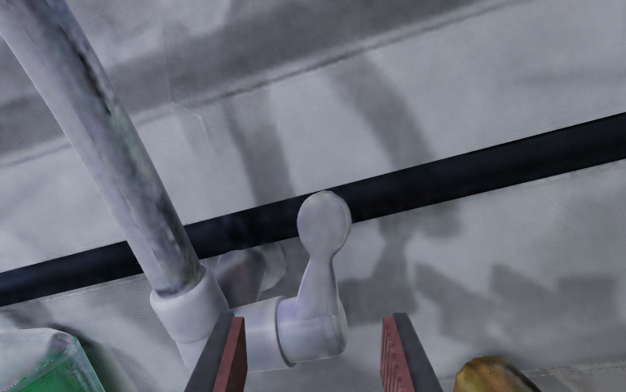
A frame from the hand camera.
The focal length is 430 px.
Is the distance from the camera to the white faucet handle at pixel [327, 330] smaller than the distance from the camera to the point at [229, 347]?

no

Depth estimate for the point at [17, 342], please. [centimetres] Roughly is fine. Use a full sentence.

The range from the camera to the point at [17, 342] is 29 cm.

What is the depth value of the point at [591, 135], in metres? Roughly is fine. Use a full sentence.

Relative to the camera, the point at [591, 135] sits at a depth of 0.22 m.

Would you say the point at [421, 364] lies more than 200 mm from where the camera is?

no

